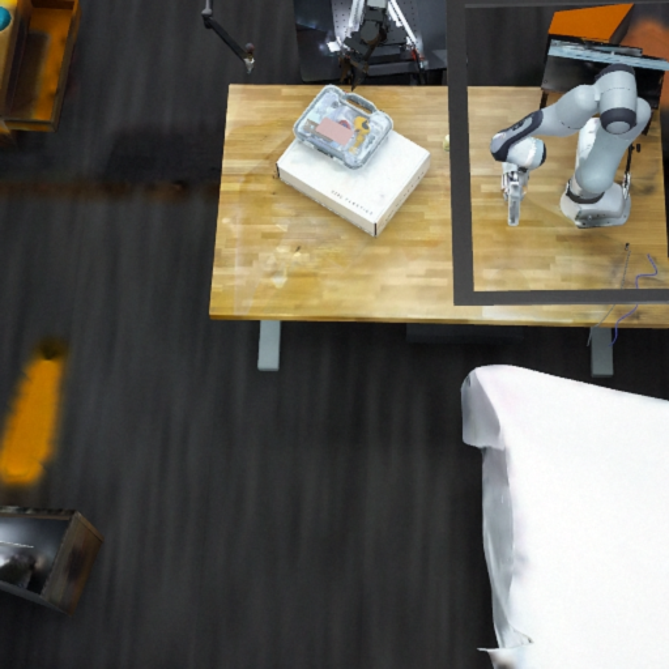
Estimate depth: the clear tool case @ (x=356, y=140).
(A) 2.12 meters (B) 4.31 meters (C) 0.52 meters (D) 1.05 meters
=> (B)
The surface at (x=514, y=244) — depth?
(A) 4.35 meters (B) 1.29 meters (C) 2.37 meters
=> (A)
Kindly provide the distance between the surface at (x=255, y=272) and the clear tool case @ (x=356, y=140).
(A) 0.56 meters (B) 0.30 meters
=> (A)
